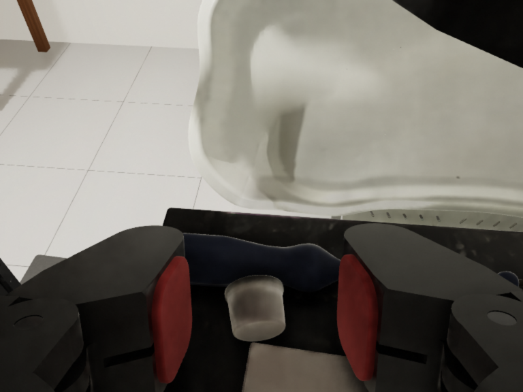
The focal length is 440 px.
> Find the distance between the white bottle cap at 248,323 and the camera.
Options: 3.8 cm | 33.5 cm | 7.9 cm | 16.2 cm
16.2 cm
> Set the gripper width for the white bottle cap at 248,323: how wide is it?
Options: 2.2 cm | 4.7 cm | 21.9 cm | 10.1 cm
2.2 cm
